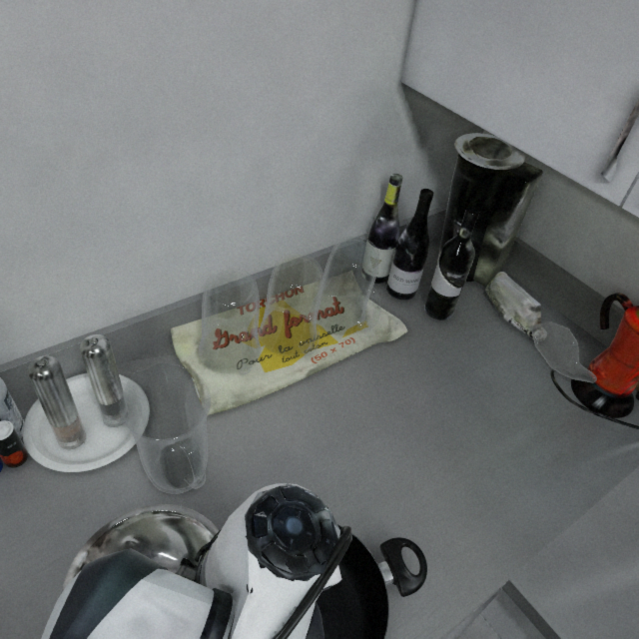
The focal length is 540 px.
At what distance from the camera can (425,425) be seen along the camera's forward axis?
3.688 feet

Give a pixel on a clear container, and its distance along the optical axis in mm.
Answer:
[353,273], 1143 mm

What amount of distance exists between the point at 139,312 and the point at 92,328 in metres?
0.097

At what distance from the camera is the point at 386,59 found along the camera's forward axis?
43.09 inches

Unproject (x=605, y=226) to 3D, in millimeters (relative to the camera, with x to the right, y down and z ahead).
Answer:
(661, -216, 1254)

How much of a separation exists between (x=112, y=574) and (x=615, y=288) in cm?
127.7

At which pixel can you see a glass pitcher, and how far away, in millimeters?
(180, 418), 978 millimeters

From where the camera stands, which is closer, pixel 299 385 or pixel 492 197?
pixel 299 385

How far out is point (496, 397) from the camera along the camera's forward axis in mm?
1195

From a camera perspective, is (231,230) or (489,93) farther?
(231,230)

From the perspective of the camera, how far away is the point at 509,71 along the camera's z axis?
36.74 inches

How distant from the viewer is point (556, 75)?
0.868 m

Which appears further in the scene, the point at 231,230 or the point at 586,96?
the point at 231,230

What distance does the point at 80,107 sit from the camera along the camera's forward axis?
0.810m

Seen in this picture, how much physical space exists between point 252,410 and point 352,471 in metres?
0.239

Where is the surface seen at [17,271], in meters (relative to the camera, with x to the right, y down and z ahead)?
(-0.510, -0.082, 0.916)

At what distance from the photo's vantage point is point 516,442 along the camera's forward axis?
111.5cm

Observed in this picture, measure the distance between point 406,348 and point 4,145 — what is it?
0.883m

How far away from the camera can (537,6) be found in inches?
33.62
